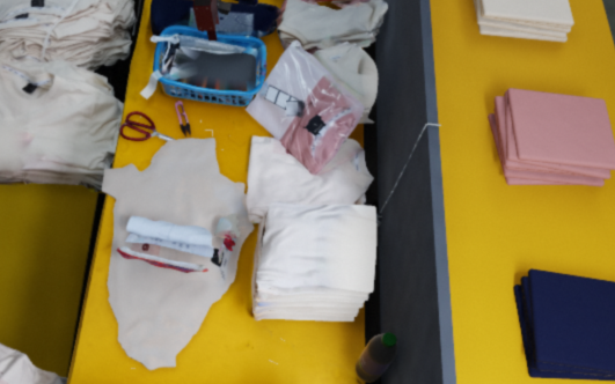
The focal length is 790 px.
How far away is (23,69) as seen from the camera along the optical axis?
2350 millimetres

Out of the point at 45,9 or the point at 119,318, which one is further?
the point at 45,9

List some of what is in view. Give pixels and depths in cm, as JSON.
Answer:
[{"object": "cream clothes", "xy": [308, 19], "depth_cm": 225.8}, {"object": "clear bag", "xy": [323, 104], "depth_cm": 204.8}, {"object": "dark bottle", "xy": [368, 369], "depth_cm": 176.3}]

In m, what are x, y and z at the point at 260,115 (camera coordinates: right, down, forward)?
(-0.129, -0.210, 2.153)

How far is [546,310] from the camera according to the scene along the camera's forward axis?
6.326 ft

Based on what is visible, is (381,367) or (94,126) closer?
(381,367)

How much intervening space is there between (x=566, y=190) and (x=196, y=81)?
106.9 cm

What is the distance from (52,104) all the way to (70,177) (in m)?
0.224

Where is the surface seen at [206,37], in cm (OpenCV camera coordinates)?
(-28.0, -43.0, 219.0)

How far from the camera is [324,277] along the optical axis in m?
1.747

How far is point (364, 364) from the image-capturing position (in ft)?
5.796

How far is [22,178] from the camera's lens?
2262 mm

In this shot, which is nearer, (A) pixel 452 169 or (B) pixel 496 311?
(B) pixel 496 311

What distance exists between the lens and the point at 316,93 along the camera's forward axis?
2047 millimetres

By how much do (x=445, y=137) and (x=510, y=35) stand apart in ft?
1.575

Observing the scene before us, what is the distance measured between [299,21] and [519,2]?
713 millimetres

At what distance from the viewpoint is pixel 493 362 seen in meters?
1.919

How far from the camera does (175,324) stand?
181.5 centimetres
